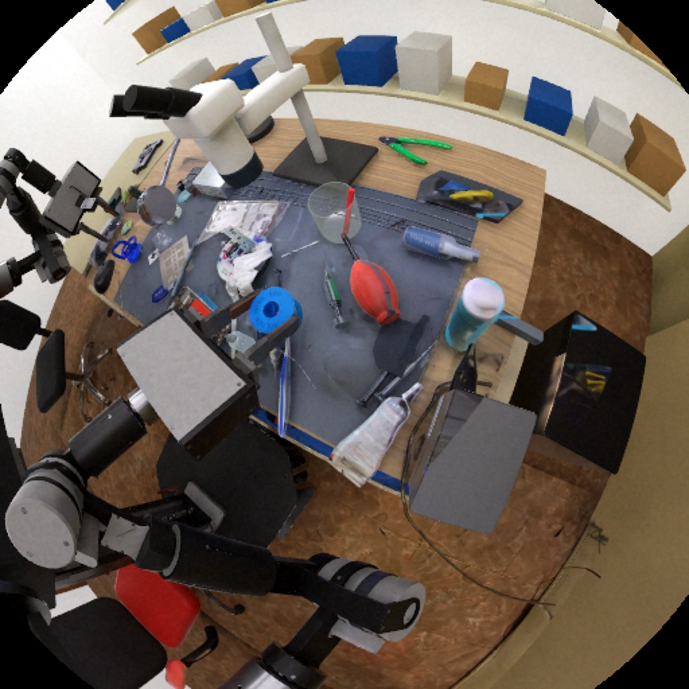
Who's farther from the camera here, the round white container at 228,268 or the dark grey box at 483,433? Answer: the round white container
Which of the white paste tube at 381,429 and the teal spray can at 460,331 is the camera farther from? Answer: the white paste tube
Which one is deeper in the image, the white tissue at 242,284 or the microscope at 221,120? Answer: the white tissue
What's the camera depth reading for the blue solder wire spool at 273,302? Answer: around 32.8 cm
